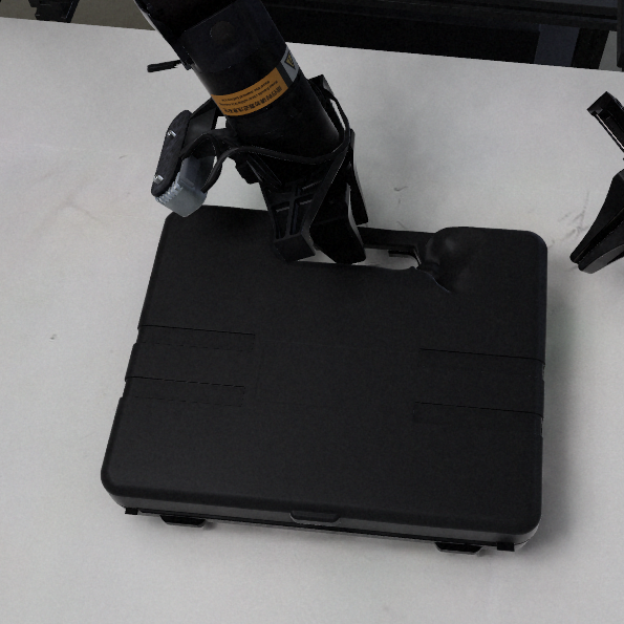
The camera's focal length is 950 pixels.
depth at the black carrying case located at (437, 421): 59.3 centimetres
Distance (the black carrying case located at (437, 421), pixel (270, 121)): 21.3 centimetres
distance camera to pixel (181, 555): 62.5 centimetres
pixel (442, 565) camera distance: 60.6 centimetres
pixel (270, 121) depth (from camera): 57.8 centimetres
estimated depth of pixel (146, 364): 62.7 centimetres
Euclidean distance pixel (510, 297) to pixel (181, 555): 27.3 centimetres
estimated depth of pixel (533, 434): 58.2 centimetres
